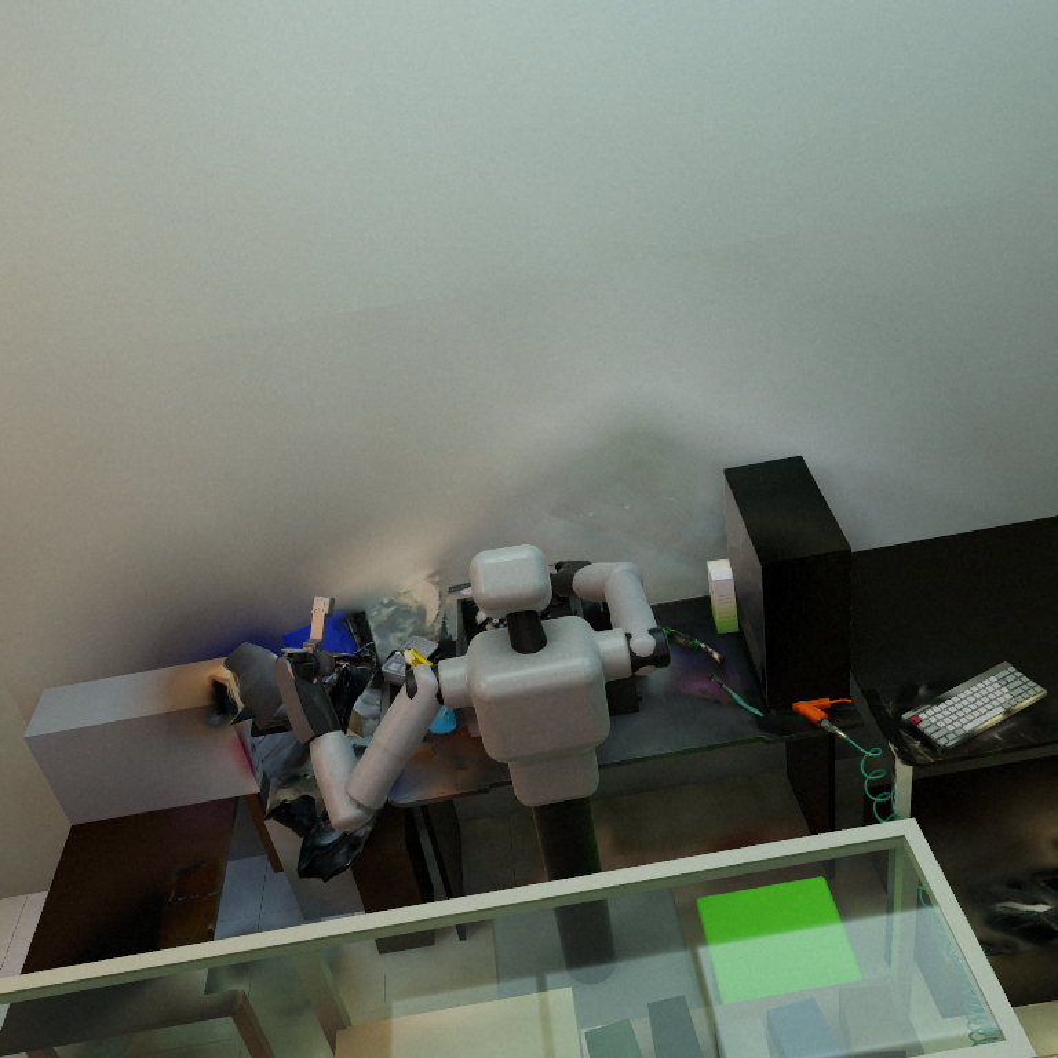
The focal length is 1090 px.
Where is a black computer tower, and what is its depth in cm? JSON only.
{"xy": [803, 553], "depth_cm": 243.8}
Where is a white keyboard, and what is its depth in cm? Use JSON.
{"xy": [1018, 690], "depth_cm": 249.0}
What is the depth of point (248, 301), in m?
2.527
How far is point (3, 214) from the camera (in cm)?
237.6
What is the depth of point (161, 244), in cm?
244.1
